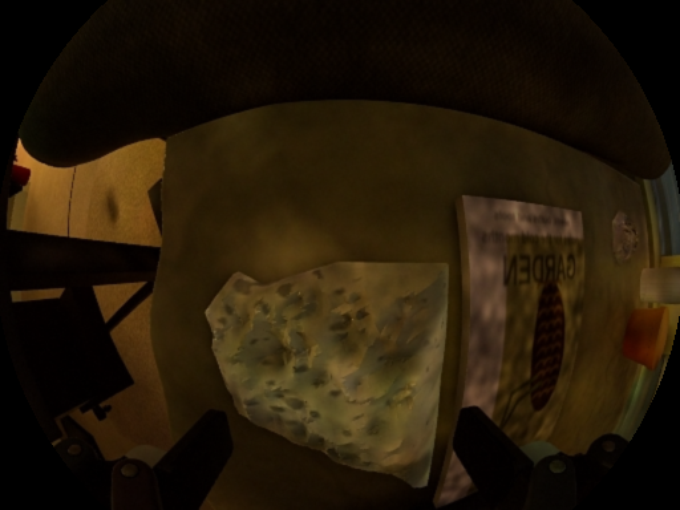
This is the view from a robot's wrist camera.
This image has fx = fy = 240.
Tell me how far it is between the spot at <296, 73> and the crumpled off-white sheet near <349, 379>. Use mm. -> 168
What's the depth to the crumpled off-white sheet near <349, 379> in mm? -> 91
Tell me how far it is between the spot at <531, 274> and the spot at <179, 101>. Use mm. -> 260
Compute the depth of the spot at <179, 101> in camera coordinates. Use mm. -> 118
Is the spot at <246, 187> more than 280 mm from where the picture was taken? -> No
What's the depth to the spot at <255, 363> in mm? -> 105
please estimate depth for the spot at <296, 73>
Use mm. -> 115
